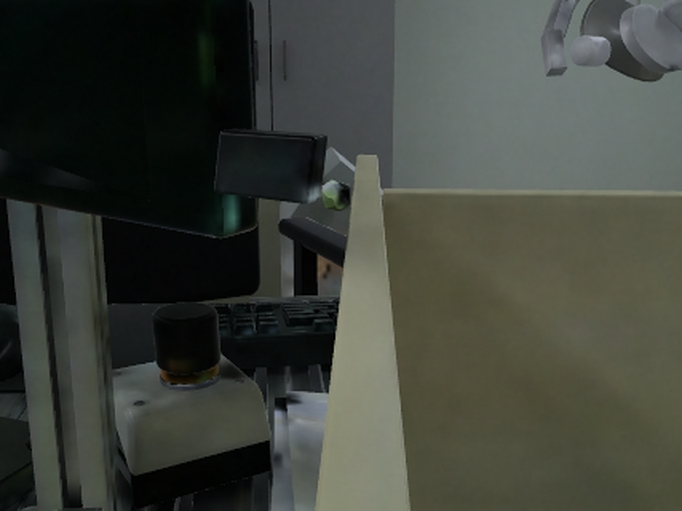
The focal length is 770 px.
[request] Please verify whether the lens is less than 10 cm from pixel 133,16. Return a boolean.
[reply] false
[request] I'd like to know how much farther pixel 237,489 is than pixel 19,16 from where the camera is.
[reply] Just about 19.3 cm.
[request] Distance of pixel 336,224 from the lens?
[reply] Pixel 336,224 sits about 171.0 cm away.
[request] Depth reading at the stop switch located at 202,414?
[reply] 39.9 cm from the camera.
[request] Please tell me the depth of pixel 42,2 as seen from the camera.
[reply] Maybe 21.5 cm.
